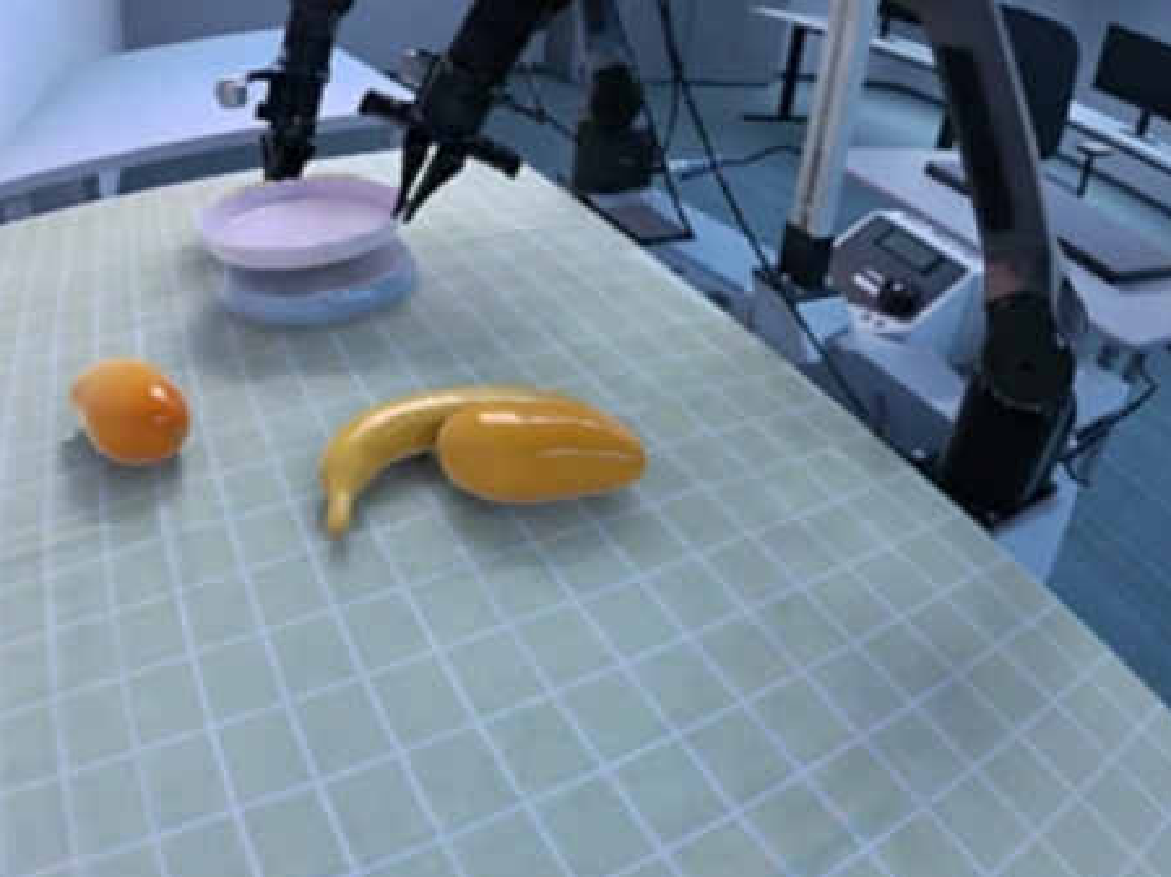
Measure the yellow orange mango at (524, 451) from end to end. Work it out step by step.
Physical size ≈ 12.4 cm
Edges: (431, 451), (644, 451)
Size in pixels = 644 - 431 = 213 px
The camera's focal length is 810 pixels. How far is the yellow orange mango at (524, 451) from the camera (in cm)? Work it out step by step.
Distance from the camera = focal length · physical size / size in pixels = 810 · 12.4 / 213 = 47.2 cm
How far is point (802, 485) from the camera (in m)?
0.52
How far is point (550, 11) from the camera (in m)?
0.55
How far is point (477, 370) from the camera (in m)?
0.59
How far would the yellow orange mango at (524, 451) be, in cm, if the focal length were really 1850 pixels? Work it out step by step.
Distance from the camera = focal length · physical size / size in pixels = 1850 · 12.4 / 213 = 107.7 cm
